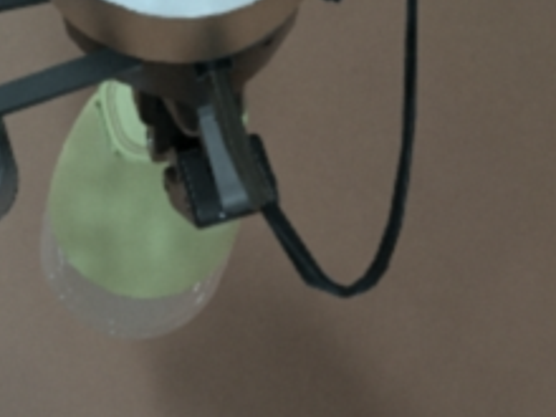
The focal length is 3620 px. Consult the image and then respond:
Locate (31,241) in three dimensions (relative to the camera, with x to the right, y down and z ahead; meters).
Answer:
(-0.099, 0.013, 1.457)

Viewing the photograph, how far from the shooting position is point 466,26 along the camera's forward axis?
148.3cm

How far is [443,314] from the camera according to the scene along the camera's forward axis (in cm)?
145.4

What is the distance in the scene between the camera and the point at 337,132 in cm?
147.1

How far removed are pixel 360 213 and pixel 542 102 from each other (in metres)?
0.088

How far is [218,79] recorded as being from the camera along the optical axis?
40.81 inches

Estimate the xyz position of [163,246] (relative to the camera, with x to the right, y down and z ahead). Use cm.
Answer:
(-4.1, 1.4, 129.9)

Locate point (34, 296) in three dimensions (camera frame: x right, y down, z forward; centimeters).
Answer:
(-9.8, 3.5, 145.1)

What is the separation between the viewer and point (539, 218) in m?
1.465

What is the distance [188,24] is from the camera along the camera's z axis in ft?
3.210

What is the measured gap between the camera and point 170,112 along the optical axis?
110.7cm

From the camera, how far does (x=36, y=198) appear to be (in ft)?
4.793

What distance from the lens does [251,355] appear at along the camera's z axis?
1448 millimetres
